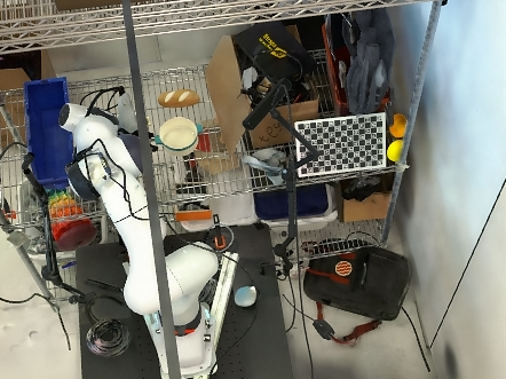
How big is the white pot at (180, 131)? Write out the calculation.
Actual size ≈ 13.6 cm
Opposite edges: (170, 154), (185, 117)
Apparent size = √((185 − 170)² + (154 − 117)²) = 40 px
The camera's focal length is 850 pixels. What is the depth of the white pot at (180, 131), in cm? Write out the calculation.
Depth = focal length × actual size / apparent size = 850 × 13.6 / 40 = 289.0 cm
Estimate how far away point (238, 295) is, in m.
2.54
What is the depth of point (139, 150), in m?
2.17
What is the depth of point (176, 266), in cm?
214.6
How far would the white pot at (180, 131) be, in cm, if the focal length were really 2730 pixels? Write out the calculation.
Depth = focal length × actual size / apparent size = 2730 × 13.6 / 40 = 928.2 cm
